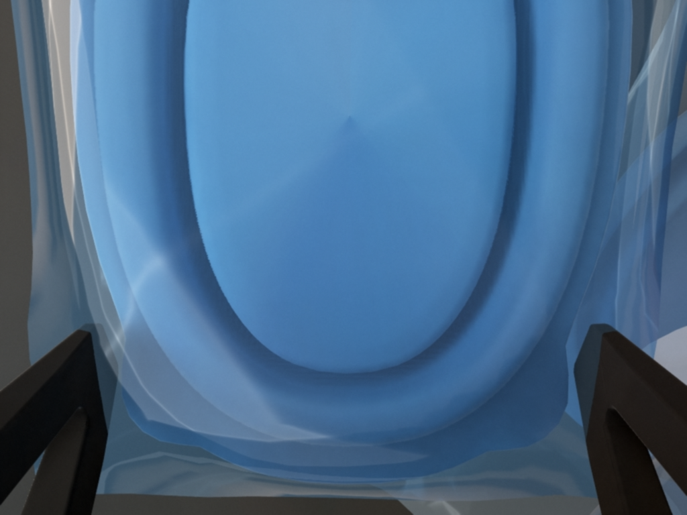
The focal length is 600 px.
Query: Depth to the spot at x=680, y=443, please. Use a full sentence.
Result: The camera's distance to the spot at x=680, y=443 comes out to 8.3 centimetres.
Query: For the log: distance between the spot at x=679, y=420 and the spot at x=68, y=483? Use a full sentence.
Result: Taking depth into account, the spot at x=679, y=420 and the spot at x=68, y=483 are 9.5 centimetres apart.
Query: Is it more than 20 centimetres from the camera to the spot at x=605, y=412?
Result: nope
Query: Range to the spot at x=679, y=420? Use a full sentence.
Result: The camera is separated from the spot at x=679, y=420 by 8.3 centimetres.
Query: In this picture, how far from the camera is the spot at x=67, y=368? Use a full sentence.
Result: The spot at x=67, y=368 sits 9.7 centimetres from the camera.
